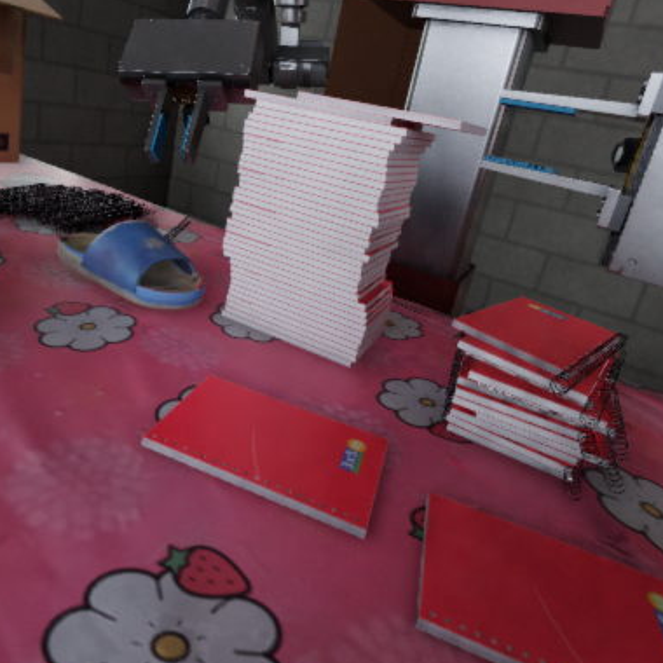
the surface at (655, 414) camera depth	48.3 cm
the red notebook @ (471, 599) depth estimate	24.8 cm
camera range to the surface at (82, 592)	20.8 cm
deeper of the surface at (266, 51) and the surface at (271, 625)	the surface at (266, 51)
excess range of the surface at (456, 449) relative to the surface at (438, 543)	8.8 cm
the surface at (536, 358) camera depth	34.3 cm
